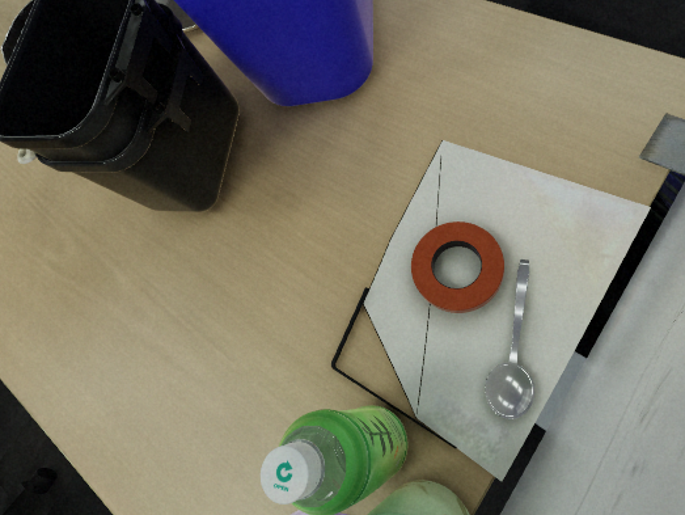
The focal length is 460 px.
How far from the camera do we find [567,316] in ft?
1.389

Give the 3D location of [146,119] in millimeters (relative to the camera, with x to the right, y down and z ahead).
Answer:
(-185, -130, 442)

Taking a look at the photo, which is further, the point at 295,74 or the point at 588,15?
the point at 588,15

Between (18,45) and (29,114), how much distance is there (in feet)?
0.211

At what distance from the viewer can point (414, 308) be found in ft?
1.547

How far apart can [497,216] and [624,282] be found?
0.811 metres

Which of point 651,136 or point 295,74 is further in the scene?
point 295,74

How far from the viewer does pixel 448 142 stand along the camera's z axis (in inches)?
20.18

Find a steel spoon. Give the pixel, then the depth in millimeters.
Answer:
(500, 396), 420 millimeters

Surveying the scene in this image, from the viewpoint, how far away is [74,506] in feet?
4.523

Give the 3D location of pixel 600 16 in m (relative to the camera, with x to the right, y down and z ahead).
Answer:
(0.766, -0.714, 1.296)

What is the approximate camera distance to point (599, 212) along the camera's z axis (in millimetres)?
440

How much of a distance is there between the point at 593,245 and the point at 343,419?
29.7cm

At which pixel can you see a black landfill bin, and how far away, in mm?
(74, 39), 500 mm

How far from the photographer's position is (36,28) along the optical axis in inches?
18.21

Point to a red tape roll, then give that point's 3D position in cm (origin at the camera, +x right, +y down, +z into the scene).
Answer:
(491, 269), at (14.6, 1.1, 44.0)

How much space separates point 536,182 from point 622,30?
115.4cm

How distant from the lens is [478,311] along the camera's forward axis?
45.1 cm

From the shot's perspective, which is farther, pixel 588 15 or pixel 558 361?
pixel 588 15

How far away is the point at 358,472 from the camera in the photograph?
0.297m

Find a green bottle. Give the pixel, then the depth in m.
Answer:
(346, 450), 0.294 m
